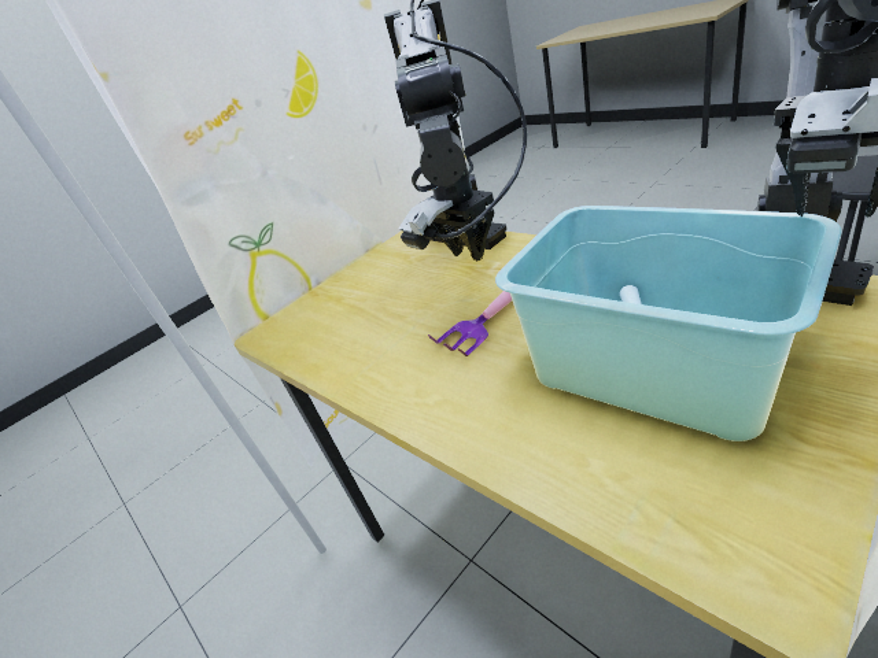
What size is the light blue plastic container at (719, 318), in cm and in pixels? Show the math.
True size ≈ 31.8 cm
Edges: (518, 252), (795, 334)
Size in the image = √((795 − 518)² + (334 − 252)²) = 289 px
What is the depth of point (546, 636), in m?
1.094
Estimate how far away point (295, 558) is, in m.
1.419
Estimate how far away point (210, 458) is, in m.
1.872
